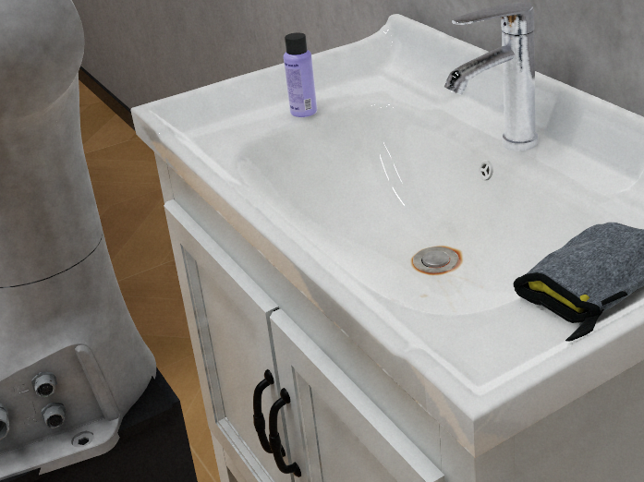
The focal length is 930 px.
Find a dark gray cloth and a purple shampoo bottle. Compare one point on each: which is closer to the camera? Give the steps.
Dark gray cloth: at (600, 250), depth ≈ 93.4 cm
Purple shampoo bottle: at (303, 63), depth ≈ 132.0 cm
Compare the depths: 93.4 < 132.0
Answer: dark gray cloth
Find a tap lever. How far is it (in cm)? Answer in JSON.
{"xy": [514, 18], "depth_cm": 115.2}
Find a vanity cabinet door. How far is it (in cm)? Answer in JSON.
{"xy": [343, 422], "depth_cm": 102.3}
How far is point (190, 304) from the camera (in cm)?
138.2
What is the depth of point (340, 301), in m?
0.903
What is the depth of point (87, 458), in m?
0.704
